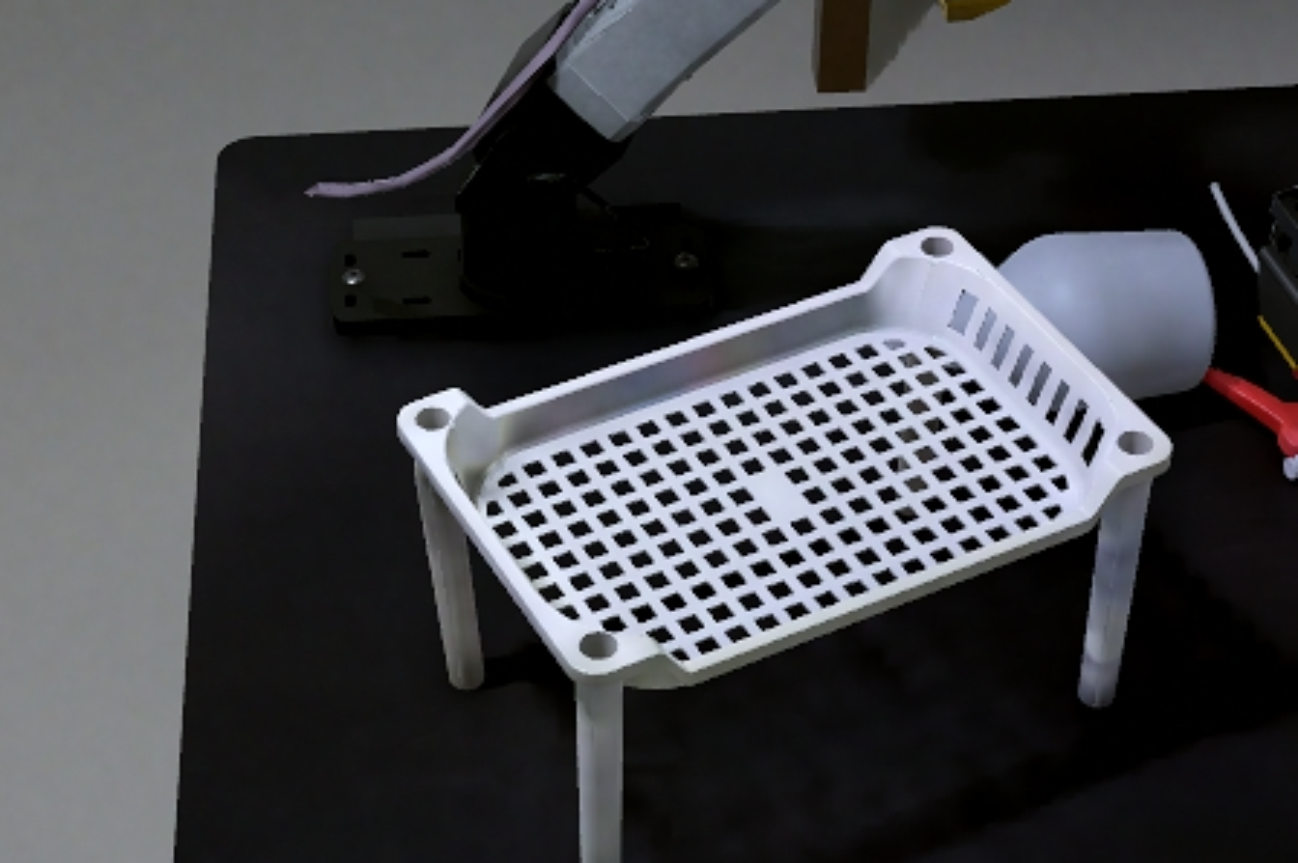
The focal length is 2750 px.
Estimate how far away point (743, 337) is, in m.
1.221
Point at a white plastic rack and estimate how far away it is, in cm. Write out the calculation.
Pixel: (890, 299)
Endpoints: (449, 678), (1132, 404)
Span in the image = √((1132 - 449)² + (678 - 404)²) = 736 px
True span ≈ 32.6 cm
Depth = focal length · true span / span in the image = 2750 · 32.6 / 736 = 121.8 cm
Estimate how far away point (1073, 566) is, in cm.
129.9
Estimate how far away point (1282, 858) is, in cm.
116.6
